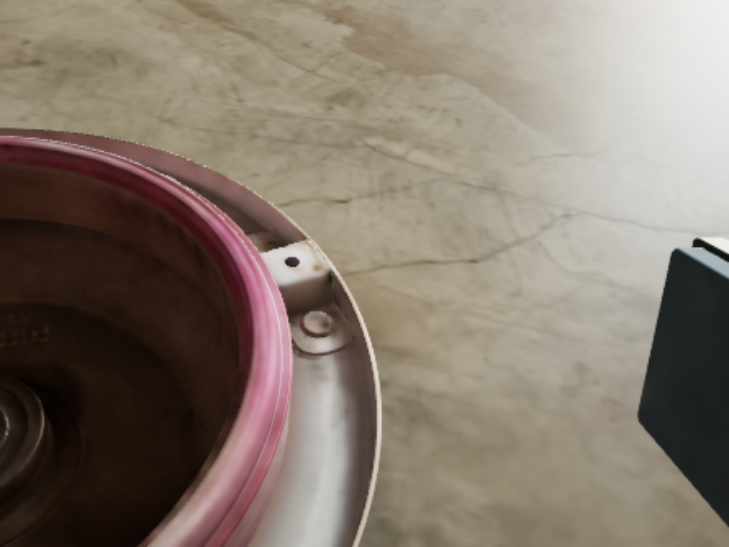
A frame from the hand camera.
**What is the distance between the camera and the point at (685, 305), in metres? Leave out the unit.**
0.078

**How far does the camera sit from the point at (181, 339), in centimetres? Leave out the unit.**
19.3

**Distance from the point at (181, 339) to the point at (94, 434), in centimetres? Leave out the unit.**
3.4

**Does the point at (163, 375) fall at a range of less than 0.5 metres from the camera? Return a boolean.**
True

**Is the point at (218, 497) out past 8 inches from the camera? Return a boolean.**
False

